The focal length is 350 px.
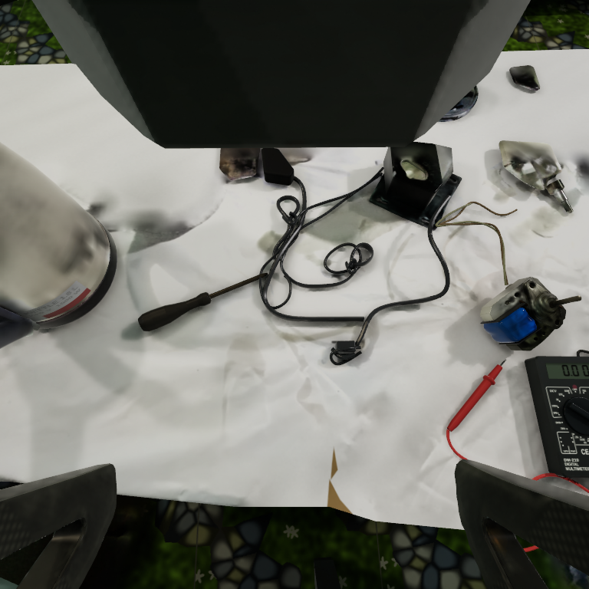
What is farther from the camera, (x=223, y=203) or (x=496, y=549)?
(x=223, y=203)

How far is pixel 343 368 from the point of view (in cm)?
40.6

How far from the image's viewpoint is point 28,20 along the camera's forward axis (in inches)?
52.53

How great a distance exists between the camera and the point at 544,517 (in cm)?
6.2

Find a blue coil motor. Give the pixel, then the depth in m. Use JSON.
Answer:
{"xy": [501, 310], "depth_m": 0.391}

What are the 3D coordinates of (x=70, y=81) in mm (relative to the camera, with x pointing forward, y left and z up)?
(573, 369, 351)

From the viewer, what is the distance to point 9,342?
1.176 feet

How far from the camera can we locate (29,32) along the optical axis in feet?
4.296

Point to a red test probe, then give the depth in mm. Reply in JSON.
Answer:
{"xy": [479, 390], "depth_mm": 386}

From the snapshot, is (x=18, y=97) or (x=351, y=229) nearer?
(x=351, y=229)

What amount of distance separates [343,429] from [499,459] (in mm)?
168

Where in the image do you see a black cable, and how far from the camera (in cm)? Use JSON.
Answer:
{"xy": [343, 347], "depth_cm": 40.1}

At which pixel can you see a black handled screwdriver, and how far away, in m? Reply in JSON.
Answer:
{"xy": [166, 313], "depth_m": 0.409}

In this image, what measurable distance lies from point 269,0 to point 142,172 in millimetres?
563

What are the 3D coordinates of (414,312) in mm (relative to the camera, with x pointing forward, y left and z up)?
(429, -149, -22)

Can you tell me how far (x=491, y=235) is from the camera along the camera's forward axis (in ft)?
1.530

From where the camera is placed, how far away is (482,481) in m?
0.081

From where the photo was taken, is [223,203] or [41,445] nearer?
[41,445]

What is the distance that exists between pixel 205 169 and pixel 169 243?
129 mm

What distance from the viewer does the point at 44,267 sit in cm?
34.4

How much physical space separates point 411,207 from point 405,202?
0.011 m
